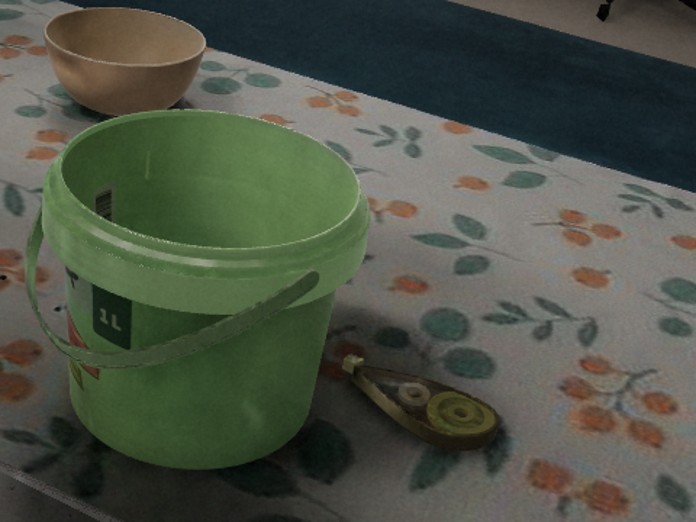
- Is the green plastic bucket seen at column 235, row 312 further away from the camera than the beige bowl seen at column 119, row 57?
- nope
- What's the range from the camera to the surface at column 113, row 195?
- 54.5 centimetres
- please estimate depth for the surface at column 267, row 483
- 50.6 centimetres
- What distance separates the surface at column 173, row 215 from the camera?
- 57.3 centimetres
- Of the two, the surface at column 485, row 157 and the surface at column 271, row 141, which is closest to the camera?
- the surface at column 271, row 141
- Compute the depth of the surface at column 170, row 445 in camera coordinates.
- 49.7 centimetres
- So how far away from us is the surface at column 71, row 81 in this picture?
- 78.3 centimetres
